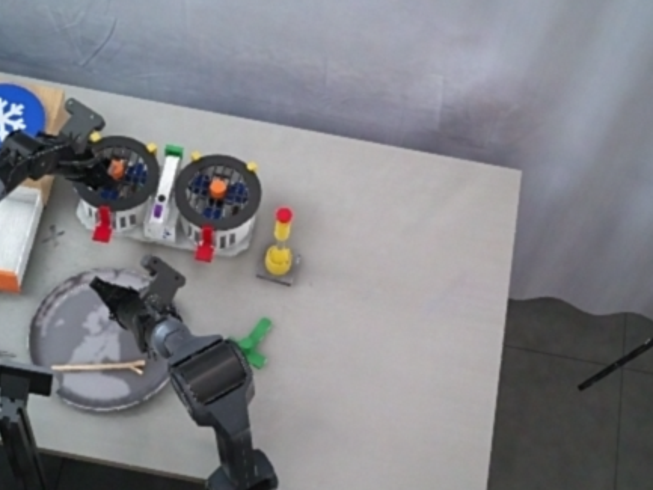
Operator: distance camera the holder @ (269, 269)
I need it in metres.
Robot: 2.36
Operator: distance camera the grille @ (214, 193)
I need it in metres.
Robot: 2.31
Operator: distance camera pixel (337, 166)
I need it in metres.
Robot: 2.49
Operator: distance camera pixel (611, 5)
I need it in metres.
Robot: 2.20
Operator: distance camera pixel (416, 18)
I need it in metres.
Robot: 2.30
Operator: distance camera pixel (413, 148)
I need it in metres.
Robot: 2.65
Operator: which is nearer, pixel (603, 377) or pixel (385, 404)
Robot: pixel (385, 404)
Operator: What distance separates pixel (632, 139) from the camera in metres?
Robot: 2.51
